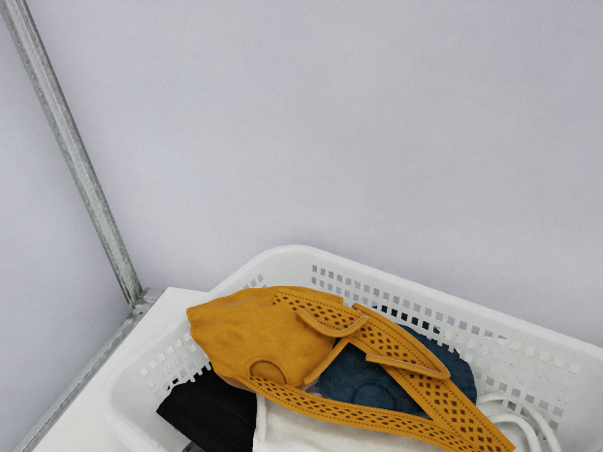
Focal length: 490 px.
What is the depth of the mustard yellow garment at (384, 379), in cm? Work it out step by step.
Real size ~ 25.5 cm
Edges: (192, 306), (488, 419)
Size in pixels = sqrt((488 - 192)**2 + (419 - 306)**2) = 317 px
Distance = focal length * real size / size in pixels = 490 * 25.5 / 317 = 39.4 cm
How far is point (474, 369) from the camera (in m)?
0.421
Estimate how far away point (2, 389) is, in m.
0.535
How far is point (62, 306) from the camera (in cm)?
60.1
